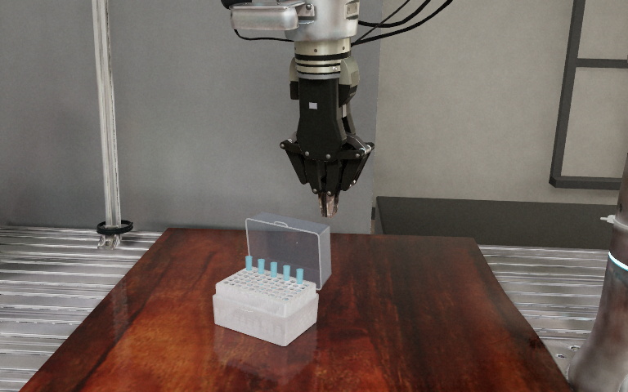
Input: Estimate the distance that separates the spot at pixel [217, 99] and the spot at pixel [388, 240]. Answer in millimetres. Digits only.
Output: 424
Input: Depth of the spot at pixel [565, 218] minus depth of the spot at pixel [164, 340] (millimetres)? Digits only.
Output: 761
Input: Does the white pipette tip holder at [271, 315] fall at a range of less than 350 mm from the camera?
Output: No
